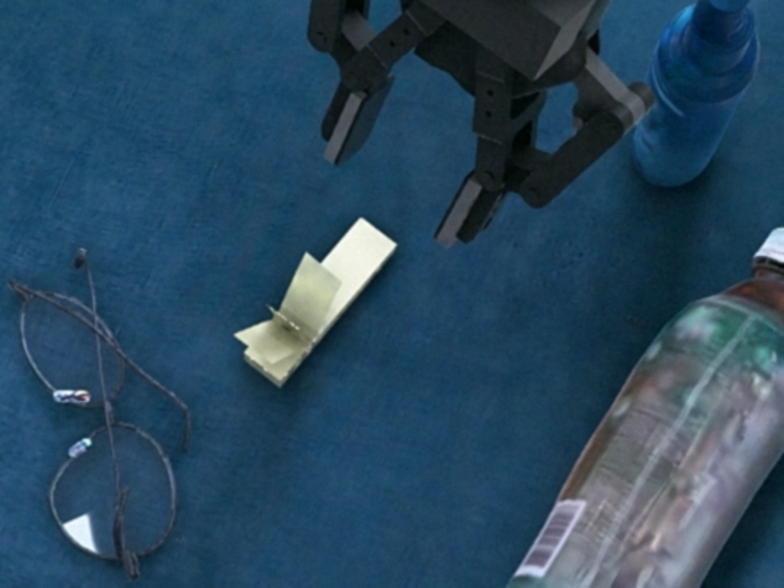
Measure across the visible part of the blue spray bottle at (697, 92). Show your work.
Real span ≈ 3.8 cm
Endpoints: (648, 68), (734, 111)
Apparent span = √((734 - 648)² + (111 - 68)²) = 96 px
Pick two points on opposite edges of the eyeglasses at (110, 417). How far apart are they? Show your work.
Real span ≈ 13.7 cm
Endpoints: (80, 248), (140, 577)
Apparent span = √((140 - 80)² + (577 - 248)²) = 334 px
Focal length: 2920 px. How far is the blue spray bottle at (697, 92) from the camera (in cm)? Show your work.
Distance = focal length · real span / apparent span = 2920 · 3.8 / 96 = 115.6 cm
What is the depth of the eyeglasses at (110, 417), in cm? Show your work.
Distance = focal length · real span / apparent span = 2920 · 13.7 / 334 = 119.8 cm
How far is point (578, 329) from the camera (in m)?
1.188
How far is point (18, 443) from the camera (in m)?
1.164
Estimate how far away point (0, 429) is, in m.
1.166
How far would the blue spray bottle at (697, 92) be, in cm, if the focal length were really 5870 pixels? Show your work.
Distance = focal length · real span / apparent span = 5870 · 3.8 / 96 = 232.4 cm
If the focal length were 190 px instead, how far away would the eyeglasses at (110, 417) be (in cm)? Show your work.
Distance = focal length · real span / apparent span = 190 · 13.7 / 334 = 7.8 cm
